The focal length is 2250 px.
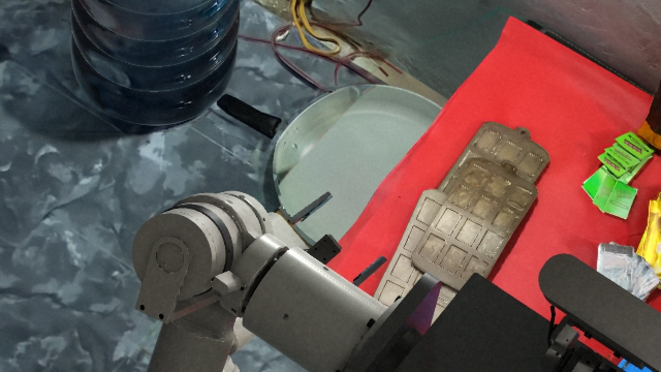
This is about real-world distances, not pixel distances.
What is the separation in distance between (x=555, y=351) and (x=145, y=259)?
0.432 m

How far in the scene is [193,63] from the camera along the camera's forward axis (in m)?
3.376

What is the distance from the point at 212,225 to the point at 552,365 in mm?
385

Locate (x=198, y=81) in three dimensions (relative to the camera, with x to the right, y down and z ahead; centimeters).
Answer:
(-20.0, -15.9, 342.5)

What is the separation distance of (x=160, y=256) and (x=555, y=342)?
413mm

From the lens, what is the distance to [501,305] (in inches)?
81.81

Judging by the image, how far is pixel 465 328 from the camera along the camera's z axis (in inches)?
81.19

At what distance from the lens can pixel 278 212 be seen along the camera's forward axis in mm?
2715

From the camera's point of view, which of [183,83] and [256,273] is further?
[183,83]

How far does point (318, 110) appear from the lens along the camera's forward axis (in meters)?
3.508

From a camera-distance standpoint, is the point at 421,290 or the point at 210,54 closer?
the point at 421,290

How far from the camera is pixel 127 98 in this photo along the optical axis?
3.422 meters

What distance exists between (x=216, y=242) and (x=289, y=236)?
58.3 centimetres

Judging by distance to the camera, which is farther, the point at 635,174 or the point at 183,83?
the point at 183,83

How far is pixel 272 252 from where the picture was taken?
7.044ft

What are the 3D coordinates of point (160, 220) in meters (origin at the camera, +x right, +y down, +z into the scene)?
(-0.160, 0.033, 2.118)

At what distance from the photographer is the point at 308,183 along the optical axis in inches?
136.10

